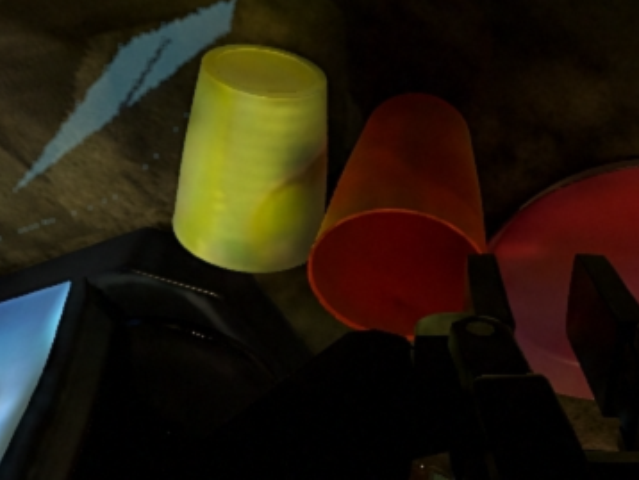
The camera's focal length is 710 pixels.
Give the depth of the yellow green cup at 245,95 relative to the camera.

around 30.2 cm

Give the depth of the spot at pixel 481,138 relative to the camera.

around 35.6 cm

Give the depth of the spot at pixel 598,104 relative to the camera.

around 33.2 cm

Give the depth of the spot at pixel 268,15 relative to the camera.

around 33.6 cm

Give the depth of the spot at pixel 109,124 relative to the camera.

around 39.4 cm

